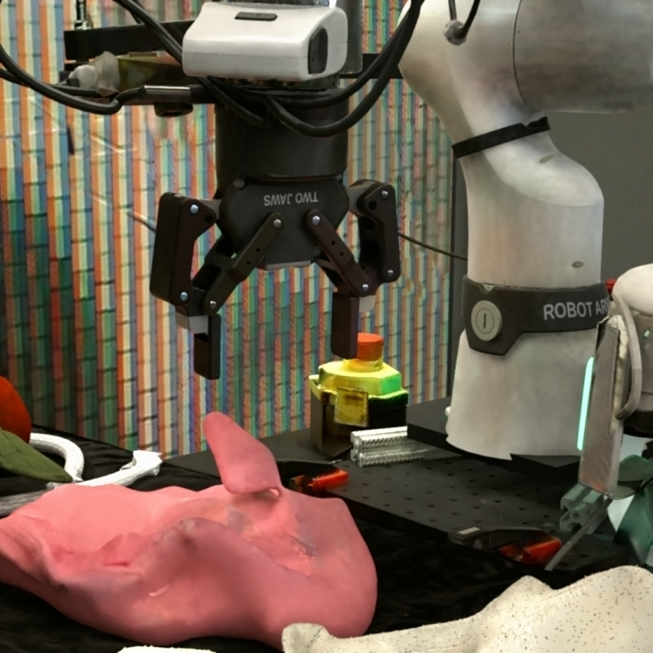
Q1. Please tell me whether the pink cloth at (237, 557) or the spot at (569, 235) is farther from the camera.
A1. spot at (569, 235)

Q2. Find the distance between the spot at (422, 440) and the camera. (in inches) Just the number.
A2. 49.5

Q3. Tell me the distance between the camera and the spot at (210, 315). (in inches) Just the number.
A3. 31.5

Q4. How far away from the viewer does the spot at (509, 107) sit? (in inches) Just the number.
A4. 46.0

